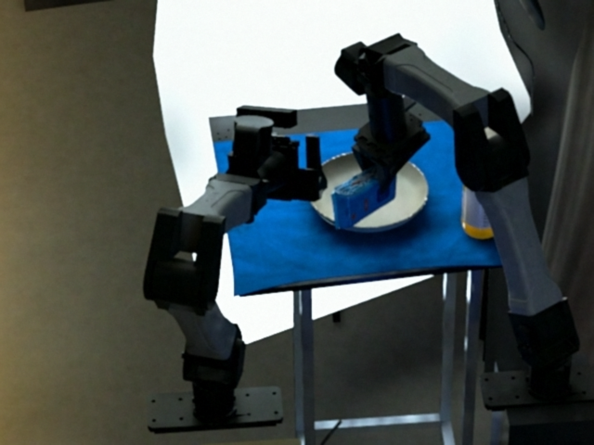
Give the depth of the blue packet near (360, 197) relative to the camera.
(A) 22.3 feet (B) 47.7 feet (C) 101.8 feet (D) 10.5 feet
(D) 10.5 feet
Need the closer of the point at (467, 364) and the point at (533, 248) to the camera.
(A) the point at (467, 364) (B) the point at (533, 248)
(B) the point at (533, 248)
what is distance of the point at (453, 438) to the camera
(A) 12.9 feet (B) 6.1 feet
(A) 12.9 feet
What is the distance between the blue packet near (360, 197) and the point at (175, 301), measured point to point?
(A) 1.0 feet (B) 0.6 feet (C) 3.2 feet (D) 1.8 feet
(D) 1.8 feet
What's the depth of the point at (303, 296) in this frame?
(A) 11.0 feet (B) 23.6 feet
(A) 11.0 feet
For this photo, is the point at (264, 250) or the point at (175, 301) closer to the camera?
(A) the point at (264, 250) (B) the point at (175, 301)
(B) the point at (175, 301)
